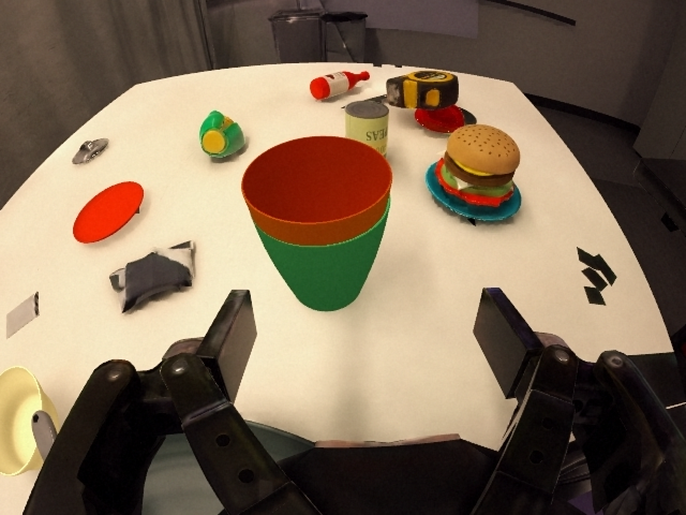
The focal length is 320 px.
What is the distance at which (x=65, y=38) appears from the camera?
2.135 ft

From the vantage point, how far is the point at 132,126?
1.465ft

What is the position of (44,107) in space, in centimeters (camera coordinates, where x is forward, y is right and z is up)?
(66.5, -99.6, 49.9)

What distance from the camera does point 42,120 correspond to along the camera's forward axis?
2.205 feet

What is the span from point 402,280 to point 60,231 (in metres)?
0.386

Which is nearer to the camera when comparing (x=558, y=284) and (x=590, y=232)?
(x=558, y=284)

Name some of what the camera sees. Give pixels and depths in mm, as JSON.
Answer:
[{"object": "red plate", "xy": [119, 203], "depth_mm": 296}, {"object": "toy burger", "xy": [482, 179], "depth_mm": 252}, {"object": "tape measure", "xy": [427, 96], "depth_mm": 339}, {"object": "orange cup", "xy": [332, 185], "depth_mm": 208}]

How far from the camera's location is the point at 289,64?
0.591m

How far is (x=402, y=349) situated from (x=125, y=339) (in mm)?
201

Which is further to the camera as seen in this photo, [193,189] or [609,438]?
[193,189]

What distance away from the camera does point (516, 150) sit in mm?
241

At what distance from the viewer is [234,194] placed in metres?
0.303

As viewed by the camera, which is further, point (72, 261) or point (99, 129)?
point (99, 129)

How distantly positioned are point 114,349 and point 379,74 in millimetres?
586

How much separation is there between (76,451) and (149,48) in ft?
5.648

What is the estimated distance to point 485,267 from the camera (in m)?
0.241

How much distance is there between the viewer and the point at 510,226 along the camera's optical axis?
27.1cm

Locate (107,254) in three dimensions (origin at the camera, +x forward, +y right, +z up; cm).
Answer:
(25.5, -22.7, 0.3)
